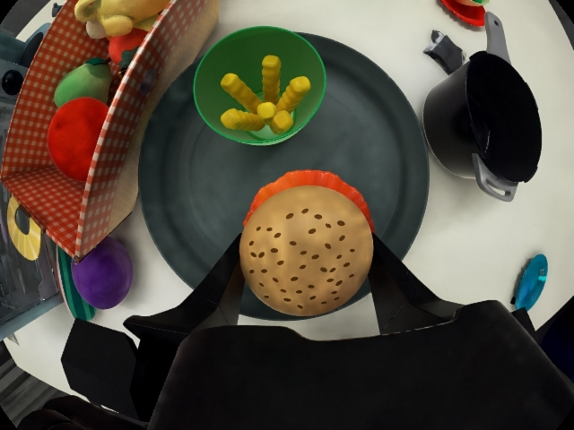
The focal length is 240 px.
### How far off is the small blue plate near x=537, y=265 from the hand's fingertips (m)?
Distance is 0.398 metres.

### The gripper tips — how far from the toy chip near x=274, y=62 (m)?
Approximately 0.120 metres.

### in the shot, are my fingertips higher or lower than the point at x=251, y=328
The fingertips are higher in the shot.

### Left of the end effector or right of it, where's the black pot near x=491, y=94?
right

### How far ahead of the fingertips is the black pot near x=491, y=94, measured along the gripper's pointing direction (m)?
Something like 0.119 metres.

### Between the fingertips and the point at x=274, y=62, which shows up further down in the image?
The fingertips are further down in the image.

